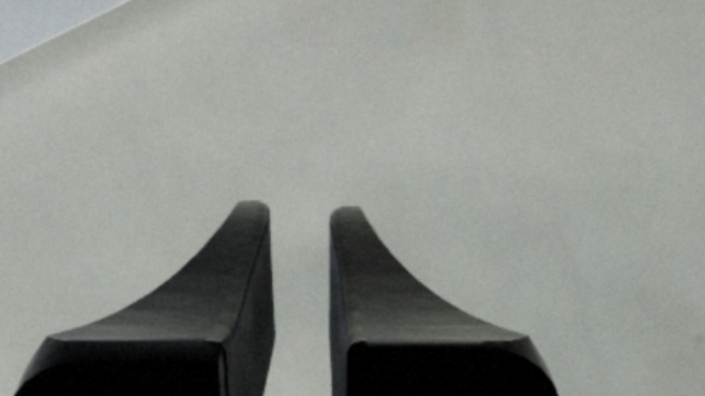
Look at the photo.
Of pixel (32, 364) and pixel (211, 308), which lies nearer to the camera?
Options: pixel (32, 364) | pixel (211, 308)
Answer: pixel (32, 364)
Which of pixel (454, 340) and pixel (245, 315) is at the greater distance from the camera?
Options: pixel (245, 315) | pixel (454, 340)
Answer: pixel (245, 315)
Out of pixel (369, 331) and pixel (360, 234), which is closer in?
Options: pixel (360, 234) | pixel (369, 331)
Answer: pixel (369, 331)
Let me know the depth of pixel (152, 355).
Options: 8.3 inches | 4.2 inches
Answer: 4.2 inches
